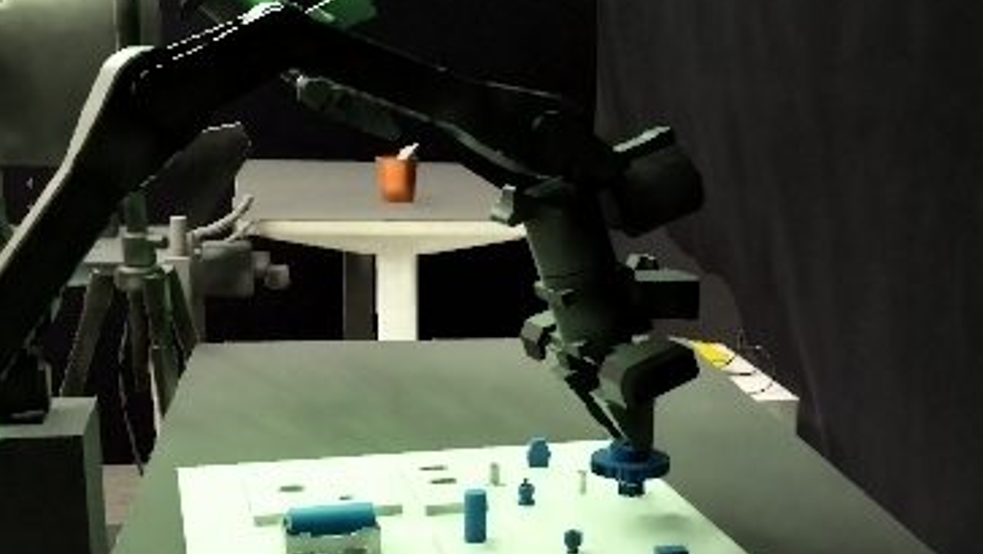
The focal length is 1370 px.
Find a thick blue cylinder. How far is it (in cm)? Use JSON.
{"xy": [320, 522], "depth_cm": 95.3}
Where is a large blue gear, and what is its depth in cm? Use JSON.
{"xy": [625, 460], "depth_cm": 104.2}
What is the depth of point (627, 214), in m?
0.986
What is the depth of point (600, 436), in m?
1.313
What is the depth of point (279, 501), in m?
1.044
